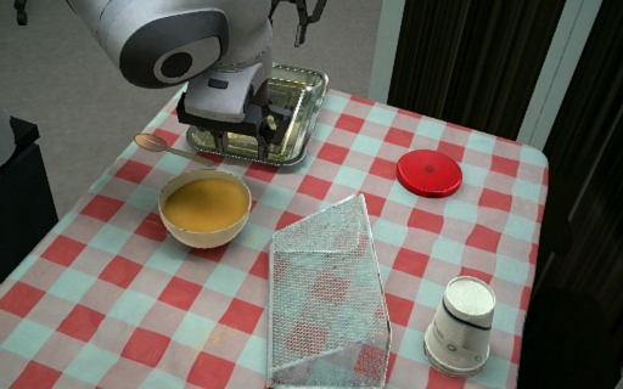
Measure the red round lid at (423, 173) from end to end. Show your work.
True span ≈ 9.8 cm
Endpoints: (395, 173), (462, 173)
Apparent span = 462 − 395 = 67 px
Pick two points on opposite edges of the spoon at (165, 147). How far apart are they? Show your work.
True span ≈ 12.6 cm
Endpoints: (134, 137), (212, 163)
Apparent span = √((212 − 134)² + (163 − 137)²) = 82 px
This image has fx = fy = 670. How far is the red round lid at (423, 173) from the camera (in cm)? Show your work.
Depth = focal length × true span / apparent span = 670 × 9.8 / 67 = 98.0 cm
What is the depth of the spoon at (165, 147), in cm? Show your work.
Depth = focal length × true span / apparent span = 670 × 12.6 / 82 = 103.0 cm
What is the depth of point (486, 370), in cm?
75.8
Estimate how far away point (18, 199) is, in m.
0.982
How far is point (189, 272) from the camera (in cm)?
82.9
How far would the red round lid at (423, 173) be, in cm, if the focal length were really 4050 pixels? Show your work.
Depth = focal length × true span / apparent span = 4050 × 9.8 / 67 = 592.4 cm
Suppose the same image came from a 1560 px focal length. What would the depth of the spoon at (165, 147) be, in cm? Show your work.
Depth = focal length × true span / apparent span = 1560 × 12.6 / 82 = 239.7 cm
